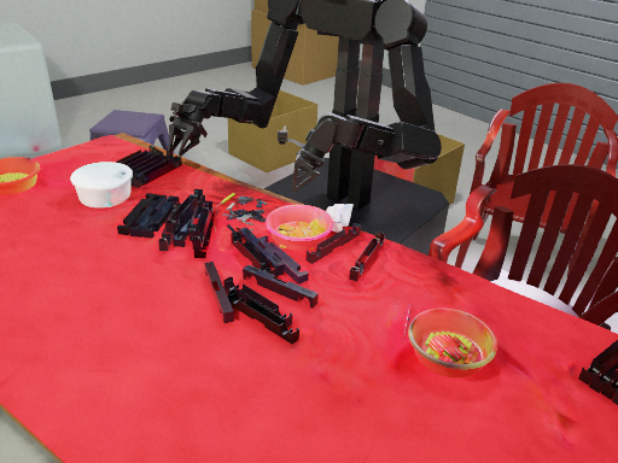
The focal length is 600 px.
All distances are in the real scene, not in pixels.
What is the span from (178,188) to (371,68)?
73.0 cm

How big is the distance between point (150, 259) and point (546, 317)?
925 mm

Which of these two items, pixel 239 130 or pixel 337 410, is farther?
pixel 239 130

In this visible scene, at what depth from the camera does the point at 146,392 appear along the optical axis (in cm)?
108.8

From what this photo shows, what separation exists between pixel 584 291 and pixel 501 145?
803 mm

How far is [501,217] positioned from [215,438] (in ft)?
3.382

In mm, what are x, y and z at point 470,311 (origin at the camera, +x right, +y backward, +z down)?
(358, -1325, 178)

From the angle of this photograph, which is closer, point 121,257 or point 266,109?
point 121,257

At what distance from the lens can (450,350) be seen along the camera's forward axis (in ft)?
3.906

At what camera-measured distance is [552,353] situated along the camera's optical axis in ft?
3.999

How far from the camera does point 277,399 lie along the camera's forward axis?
108.6 cm

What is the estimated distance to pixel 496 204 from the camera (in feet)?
7.077

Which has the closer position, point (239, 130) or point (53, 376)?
point (53, 376)

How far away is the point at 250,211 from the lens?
1.643 metres

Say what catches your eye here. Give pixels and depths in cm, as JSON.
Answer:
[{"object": "black housing", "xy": [150, 210], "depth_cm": 160.4}, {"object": "red plastic chair", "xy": [606, 294], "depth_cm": 148.8}, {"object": "round container", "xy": [485, 337], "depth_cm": 120.8}, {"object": "piled housing", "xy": [208, 205], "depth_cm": 159.3}]

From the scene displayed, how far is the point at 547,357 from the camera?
3.967ft

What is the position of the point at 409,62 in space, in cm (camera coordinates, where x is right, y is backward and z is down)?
(28.0, -166.0, -47.2)

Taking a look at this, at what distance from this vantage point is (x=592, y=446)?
1.024 metres
